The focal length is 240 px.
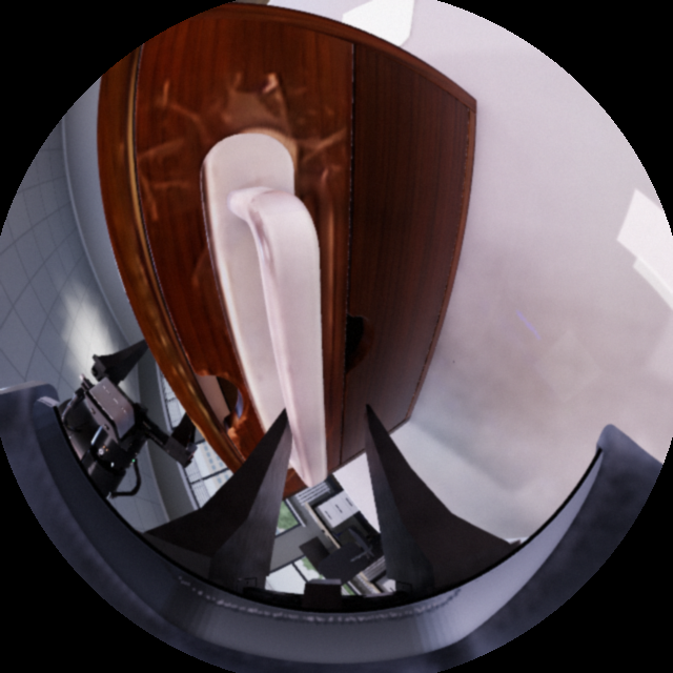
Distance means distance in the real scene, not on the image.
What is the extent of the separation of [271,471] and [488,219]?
0.202 meters

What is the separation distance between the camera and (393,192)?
0.342 feet

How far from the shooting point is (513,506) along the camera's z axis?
179mm

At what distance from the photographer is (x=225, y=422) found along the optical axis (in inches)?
4.83

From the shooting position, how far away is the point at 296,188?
7.8 centimetres

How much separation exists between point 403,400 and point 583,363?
18.2 centimetres

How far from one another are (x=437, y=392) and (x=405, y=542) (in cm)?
21.6

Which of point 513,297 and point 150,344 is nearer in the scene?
point 150,344

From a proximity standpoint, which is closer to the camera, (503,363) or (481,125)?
(481,125)

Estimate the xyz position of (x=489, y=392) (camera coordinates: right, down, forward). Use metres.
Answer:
(0.141, 0.052, 0.189)

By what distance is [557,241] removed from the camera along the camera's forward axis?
0.102 metres

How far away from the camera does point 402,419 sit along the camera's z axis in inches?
11.17

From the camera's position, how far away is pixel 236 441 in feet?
0.413

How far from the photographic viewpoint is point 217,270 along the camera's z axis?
0.075 metres

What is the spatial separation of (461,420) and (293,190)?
0.257 metres

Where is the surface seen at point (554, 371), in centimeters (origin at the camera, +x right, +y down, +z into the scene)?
(16.5, 2.7, 12.9)

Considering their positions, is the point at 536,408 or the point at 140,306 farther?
the point at 536,408

